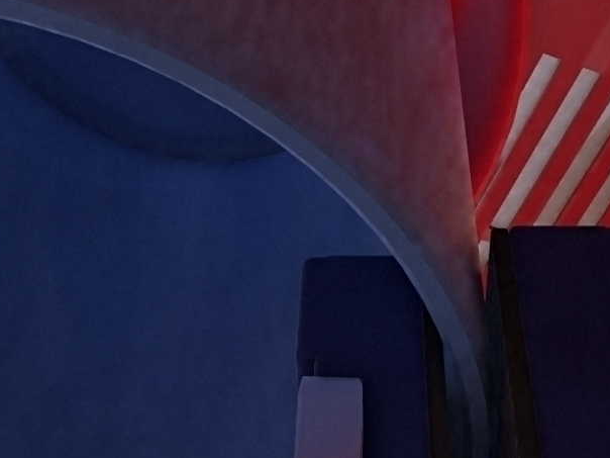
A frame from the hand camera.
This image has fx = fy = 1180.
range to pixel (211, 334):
6.7 in.
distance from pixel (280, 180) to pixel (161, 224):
0.8 in.
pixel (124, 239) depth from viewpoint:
7.4 in.
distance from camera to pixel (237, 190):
7.7 in.
